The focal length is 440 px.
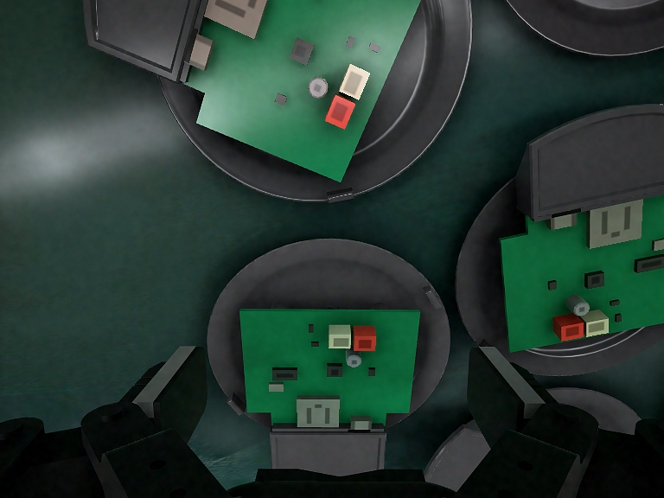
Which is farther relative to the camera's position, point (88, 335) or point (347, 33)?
point (88, 335)

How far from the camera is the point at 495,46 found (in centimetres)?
13.0

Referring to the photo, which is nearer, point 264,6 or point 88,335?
point 264,6

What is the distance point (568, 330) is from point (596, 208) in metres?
0.041

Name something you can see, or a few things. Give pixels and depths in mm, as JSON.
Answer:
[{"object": "circuit board module", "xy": [309, 331], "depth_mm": 149}]

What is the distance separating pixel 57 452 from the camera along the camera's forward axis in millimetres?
93

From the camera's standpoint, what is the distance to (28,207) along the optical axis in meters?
0.147

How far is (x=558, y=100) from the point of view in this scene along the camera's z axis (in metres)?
0.136

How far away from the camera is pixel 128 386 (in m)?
0.177

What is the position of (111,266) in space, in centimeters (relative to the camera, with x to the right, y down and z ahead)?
(-7.8, 0.6, 15.6)

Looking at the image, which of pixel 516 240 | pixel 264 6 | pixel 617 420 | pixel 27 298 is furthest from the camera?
pixel 617 420

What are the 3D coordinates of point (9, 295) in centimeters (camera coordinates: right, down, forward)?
(-11.7, 1.7, 16.0)

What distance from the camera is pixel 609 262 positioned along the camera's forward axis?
14.2 cm

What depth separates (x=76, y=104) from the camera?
134 millimetres

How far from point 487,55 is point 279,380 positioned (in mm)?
126

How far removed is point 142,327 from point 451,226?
0.119m

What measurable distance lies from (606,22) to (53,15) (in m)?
0.155

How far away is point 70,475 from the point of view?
0.092 metres
